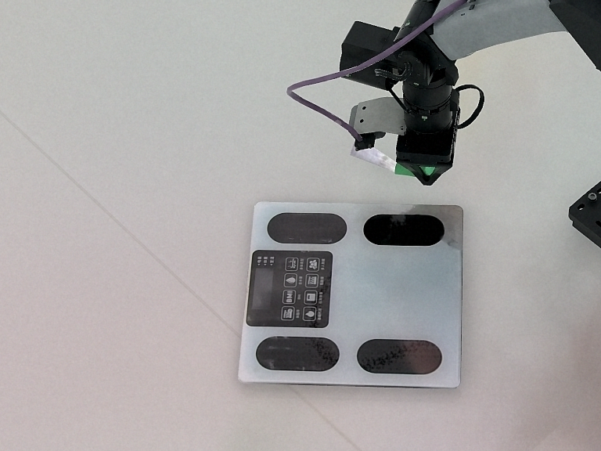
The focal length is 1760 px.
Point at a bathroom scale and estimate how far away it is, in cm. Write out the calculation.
Pixel: (395, 329)
Opposite edges: (245, 291), (462, 297)
Size in pixels = sqrt((462 - 245)**2 + (297 - 291)**2) = 217 px
Actual size ~ 26.1 cm
Depth = focal length * actual size / size in pixels = 1760 * 26.1 / 217 = 211.7 cm
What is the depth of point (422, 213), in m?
2.185
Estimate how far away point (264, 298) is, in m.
2.132
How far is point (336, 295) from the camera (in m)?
2.126
